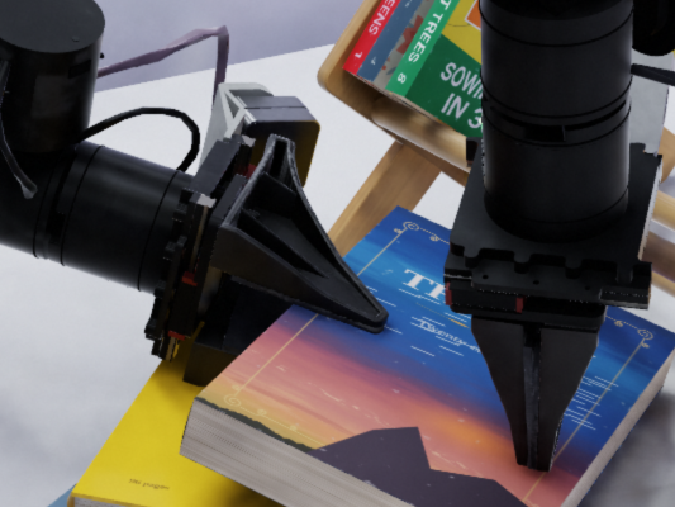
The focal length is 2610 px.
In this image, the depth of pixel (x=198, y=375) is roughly 114.4 centimeters.
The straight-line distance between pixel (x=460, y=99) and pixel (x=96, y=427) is 23.8 centimeters.
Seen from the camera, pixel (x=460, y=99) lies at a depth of 127.5 centimeters.
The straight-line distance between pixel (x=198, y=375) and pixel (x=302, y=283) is 6.9 centimeters.
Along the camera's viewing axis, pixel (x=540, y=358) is 102.1 centimeters out.
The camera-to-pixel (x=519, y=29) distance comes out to 95.3 centimeters.
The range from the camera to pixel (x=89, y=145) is 116.9 centimeters.
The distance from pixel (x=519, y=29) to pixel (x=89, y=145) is 28.2 centimeters.
